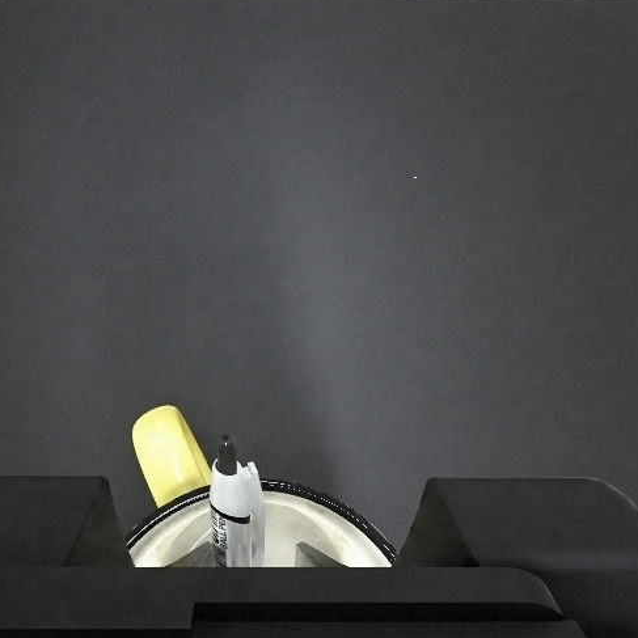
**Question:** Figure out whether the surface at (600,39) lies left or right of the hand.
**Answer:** right

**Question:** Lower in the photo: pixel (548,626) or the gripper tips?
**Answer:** pixel (548,626)

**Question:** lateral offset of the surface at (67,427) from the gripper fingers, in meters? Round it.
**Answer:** 0.08 meters left

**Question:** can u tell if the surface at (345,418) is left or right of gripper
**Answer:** right

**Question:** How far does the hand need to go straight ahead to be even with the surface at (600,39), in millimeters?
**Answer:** 232 millimeters

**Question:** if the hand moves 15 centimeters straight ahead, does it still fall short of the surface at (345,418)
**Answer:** no

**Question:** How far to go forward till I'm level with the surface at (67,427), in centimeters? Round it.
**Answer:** 8 centimeters

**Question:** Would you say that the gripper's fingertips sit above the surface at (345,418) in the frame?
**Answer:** no

